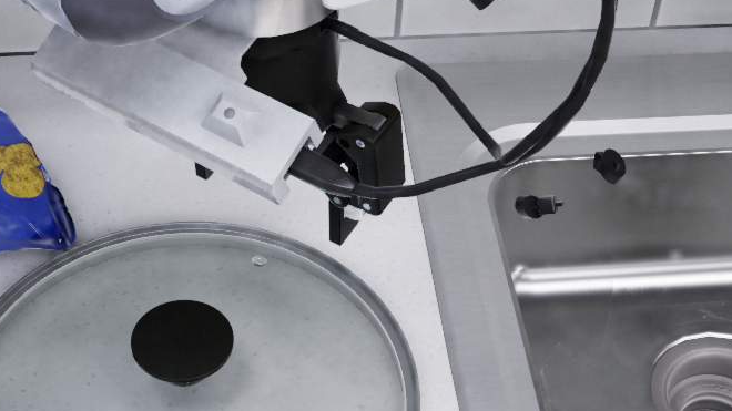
<question>If I'm looking through this camera, how far away is the spot at <321, 41>? Reply in plain English.</question>
<answer>From where the picture was taken, the spot at <321, 41> is about 67.4 cm away.</answer>
<question>The spot at <322, 145> — depth? Reply in plain English.</question>
<answer>The distance between the lens and the spot at <322, 145> is 74.3 cm.</answer>
<question>Is the spot at <203, 316> farther from the camera than the spot at <608, 238>, or is it the other way around? Reply in plain English.</question>
<answer>Between the spot at <203, 316> and the spot at <608, 238>, the more distant from the lens is the spot at <608, 238>.</answer>
